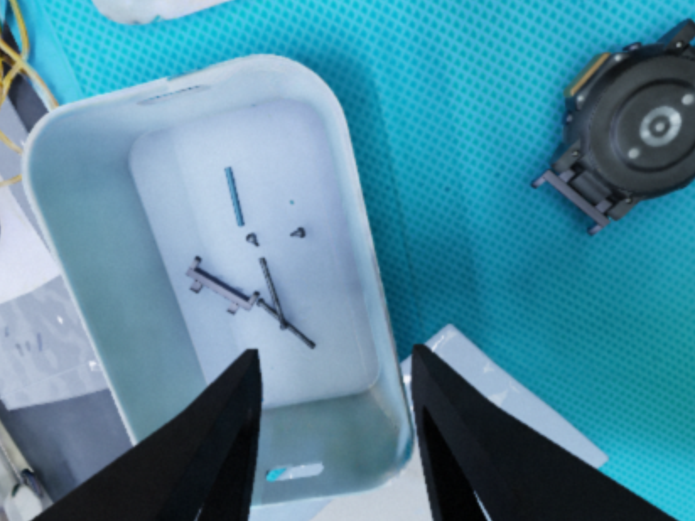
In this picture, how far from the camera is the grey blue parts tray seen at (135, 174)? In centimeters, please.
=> Close to 15.2 cm.
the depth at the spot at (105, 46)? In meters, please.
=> Roughly 0.141 m.
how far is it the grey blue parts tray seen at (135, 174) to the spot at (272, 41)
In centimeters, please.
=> roughly 6.6 cm
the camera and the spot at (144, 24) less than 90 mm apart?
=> No.
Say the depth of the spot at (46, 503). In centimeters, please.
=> About 21.7 cm from the camera.
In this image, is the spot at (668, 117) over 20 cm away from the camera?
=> No.
